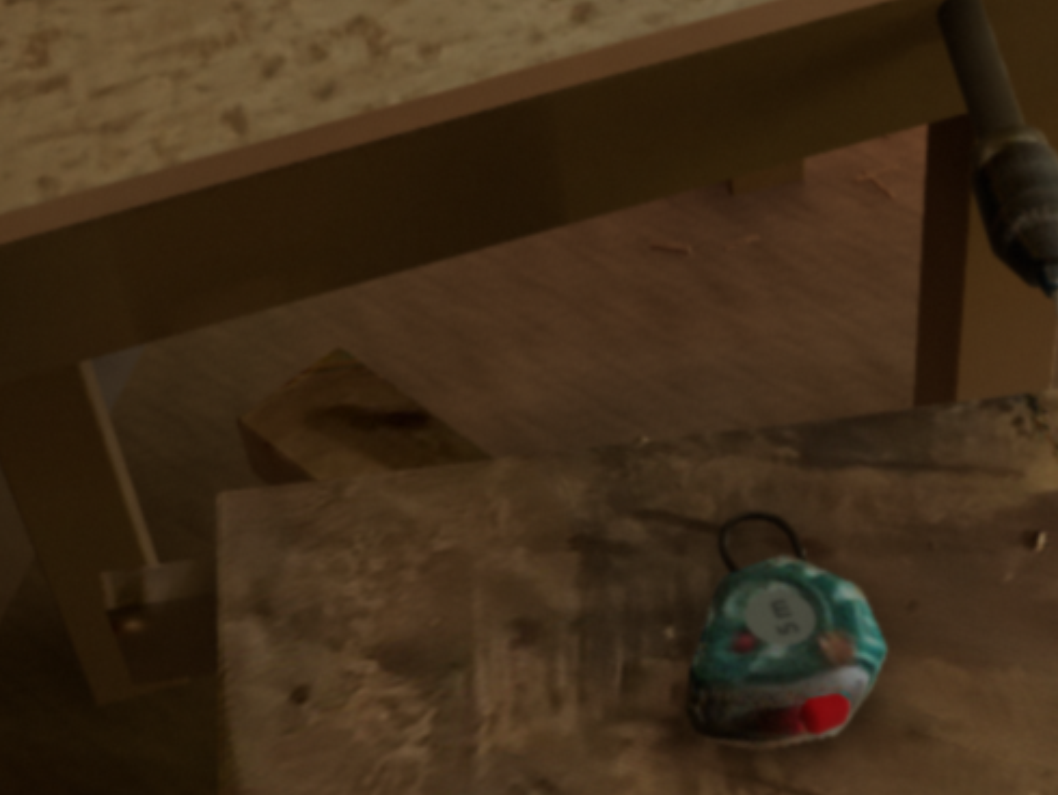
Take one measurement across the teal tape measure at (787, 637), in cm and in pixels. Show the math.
Real span ≈ 7.3 cm
Endpoints: (706, 619), (882, 658)
Span in the image = √((882 - 706)² + (658 - 619)²) = 180 px
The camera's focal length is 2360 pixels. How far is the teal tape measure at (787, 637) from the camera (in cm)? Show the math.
Depth = focal length × real span / span in the image = 2360 × 7.3 / 180 = 95.7 cm
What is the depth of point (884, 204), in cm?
205.6
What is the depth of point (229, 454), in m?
1.91
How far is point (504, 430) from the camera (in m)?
1.91
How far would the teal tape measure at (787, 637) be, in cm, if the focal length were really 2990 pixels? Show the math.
Depth = focal length × real span / span in the image = 2990 × 7.3 / 180 = 121.3 cm
